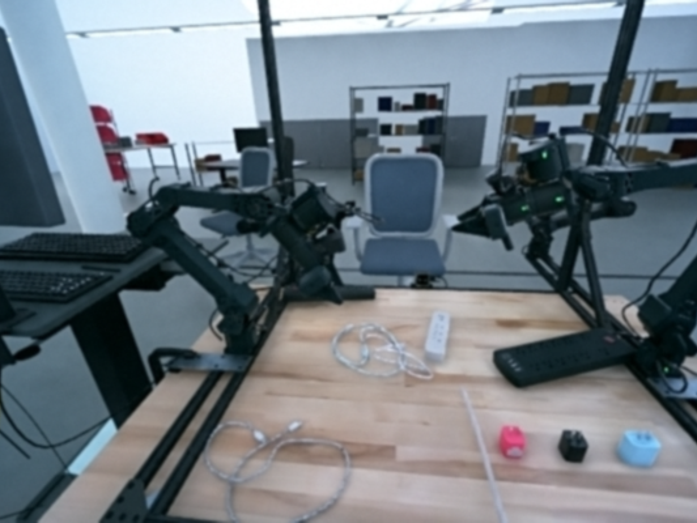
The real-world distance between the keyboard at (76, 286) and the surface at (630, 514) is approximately 41.6 inches.
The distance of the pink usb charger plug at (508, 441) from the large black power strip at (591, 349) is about 13.7 inches.
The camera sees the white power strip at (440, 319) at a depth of 33.6 inches.
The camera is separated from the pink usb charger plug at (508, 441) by 20.5 inches.
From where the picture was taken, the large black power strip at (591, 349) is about 27.6 inches away.
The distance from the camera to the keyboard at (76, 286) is 27.9 inches.
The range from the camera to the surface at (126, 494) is 19.2 inches.
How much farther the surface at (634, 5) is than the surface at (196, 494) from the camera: 7.8 inches.
